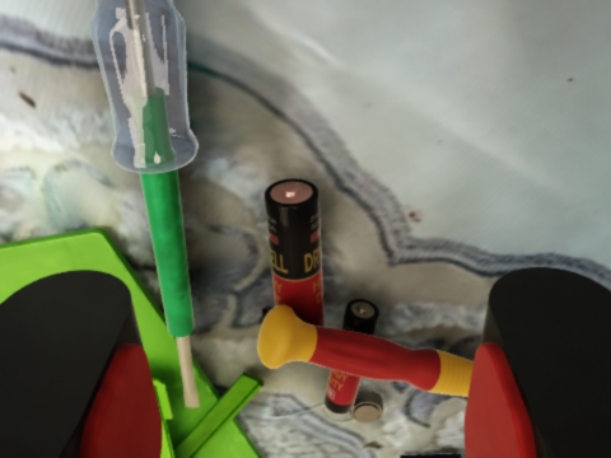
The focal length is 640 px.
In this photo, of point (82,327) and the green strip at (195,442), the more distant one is the green strip at (195,442).
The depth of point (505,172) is 16.5 centimeters.
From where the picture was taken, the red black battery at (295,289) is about 17.2 centimeters away.
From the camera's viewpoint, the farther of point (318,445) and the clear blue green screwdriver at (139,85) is point (318,445).
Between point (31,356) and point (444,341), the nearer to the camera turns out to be point (31,356).
